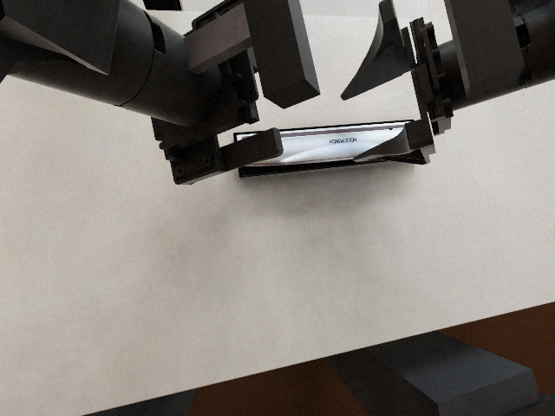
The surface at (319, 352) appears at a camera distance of 0.347m.
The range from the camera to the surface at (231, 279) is 0.346m.
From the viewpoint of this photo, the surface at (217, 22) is 0.170m away.
